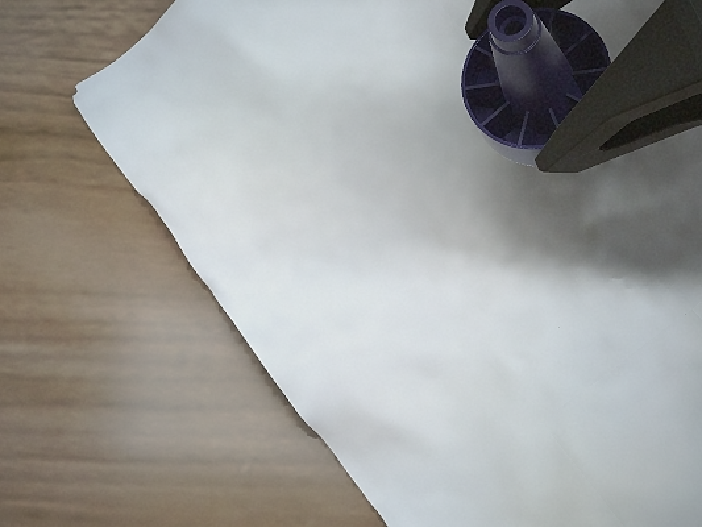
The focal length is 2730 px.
the depth at the spot at pixel (185, 506)? (Unit: inches) No need to be exact. -> 28 inches.
the depth at the spot at pixel (9, 445)? (Unit: inches) No need to be exact. -> 28 inches.
the depth at the spot at pixel (170, 316)? (Unit: inches) No need to be exact. -> 28 inches.
the depth at the spot at pixel (200, 20)? (Unit: inches) No need to be exact. -> 28 inches.
the depth at the spot at pixel (312, 166)? (Unit: inches) No need to be exact. -> 28 inches.
the depth at the spot at pixel (441, 4)? (Unit: inches) No need to be exact. -> 28 inches.
